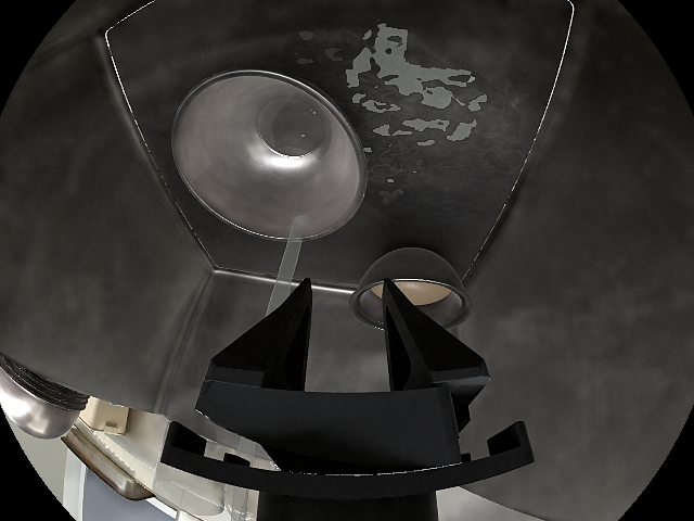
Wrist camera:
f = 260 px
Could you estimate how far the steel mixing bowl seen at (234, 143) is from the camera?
Somewhere near 24.1 cm.
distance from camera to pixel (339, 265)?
It's about 42.5 cm away.
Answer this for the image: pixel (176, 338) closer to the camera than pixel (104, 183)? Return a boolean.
False
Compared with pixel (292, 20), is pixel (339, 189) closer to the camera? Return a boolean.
False
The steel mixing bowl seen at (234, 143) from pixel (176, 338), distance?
Best guess: 36.7 cm.
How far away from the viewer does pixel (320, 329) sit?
43.7 cm or so.
